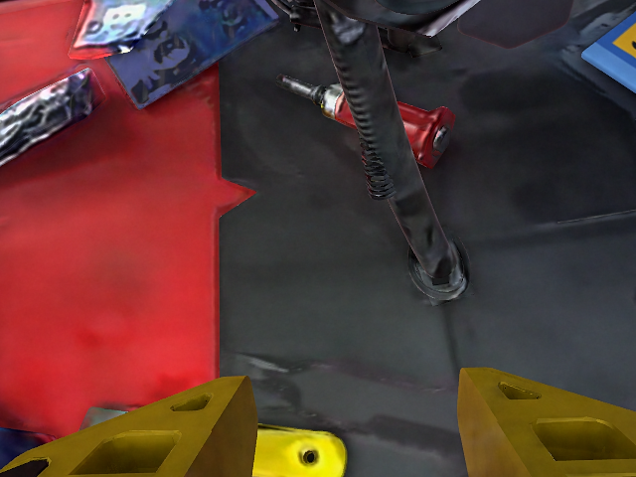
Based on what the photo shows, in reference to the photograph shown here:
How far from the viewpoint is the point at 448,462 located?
1.067 ft

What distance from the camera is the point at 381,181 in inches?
11.74

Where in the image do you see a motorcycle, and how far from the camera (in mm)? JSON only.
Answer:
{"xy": [358, 78], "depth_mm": 249}

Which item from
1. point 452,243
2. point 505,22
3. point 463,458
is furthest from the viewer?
point 452,243

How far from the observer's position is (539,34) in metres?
0.195

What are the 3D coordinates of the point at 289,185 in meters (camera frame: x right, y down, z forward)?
(-0.024, -0.045, 0.440)

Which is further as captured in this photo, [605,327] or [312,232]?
[312,232]

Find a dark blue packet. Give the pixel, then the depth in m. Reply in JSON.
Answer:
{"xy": [219, 34], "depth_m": 0.532}

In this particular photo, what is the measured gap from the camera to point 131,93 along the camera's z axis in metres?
0.518

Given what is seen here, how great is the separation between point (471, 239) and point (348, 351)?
0.414 ft

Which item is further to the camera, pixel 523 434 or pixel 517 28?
pixel 517 28

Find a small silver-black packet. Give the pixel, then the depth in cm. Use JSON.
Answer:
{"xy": [20, 135], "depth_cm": 50.2}

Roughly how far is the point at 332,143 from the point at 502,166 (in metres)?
0.144

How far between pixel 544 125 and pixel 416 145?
0.118 meters

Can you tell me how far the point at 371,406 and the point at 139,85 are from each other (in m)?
0.382

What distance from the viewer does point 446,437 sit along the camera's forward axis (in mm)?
332

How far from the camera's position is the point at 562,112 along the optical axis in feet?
1.406

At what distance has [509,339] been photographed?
0.353 m

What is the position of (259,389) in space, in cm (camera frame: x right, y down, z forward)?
(-4.1, 10.6, 36.6)

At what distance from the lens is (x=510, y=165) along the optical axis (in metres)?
0.414
